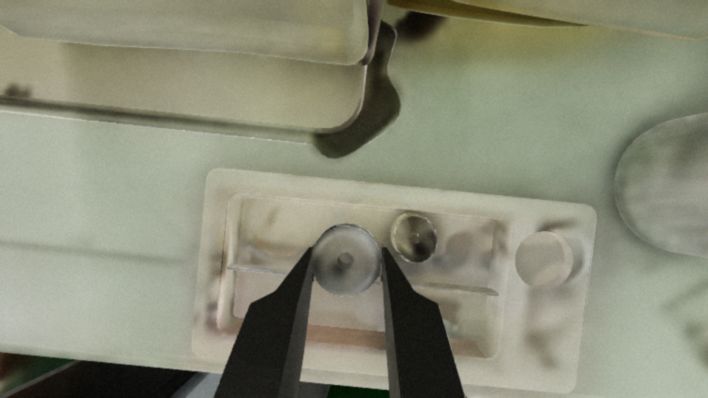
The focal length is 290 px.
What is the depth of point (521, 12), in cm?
7.2
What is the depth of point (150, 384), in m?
0.36
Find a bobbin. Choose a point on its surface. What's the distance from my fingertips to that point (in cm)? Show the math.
Where the fingertips would meet: pixel (346, 251), depth: about 11.0 cm
Bobbin: pixel (336, 272), depth: about 10.3 cm
Ahead = object depth - fingertip depth = 10.3 - 11.0 = -0.7 cm
Right of the fingertips: about -0.3 cm
Down from the fingertips: about 0.7 cm
Distance = sqrt(ahead^2 + right^2 + down^2) = sqrt((-0.7)^2 + (-0.3)^2 + 0.7^2) = 1.0 cm
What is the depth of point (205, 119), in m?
0.14
